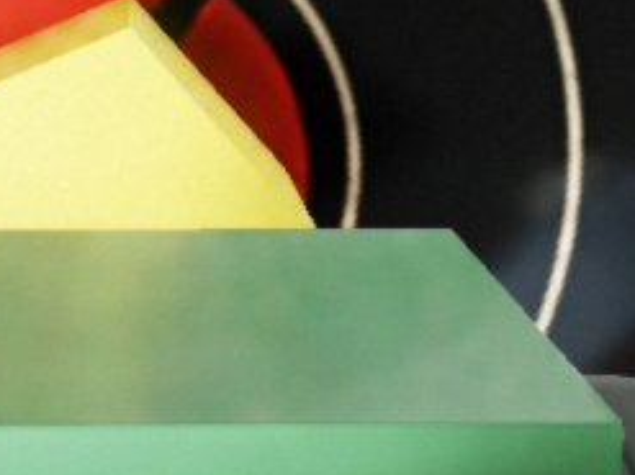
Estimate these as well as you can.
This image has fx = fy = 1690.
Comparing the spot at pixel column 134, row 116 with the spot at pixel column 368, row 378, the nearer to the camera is the spot at pixel column 368, row 378.
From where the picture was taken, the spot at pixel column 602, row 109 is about 18.3 centimetres away.
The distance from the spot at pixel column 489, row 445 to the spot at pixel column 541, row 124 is 11.3 centimetres.
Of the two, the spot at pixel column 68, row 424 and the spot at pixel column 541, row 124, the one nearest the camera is the spot at pixel column 68, row 424.
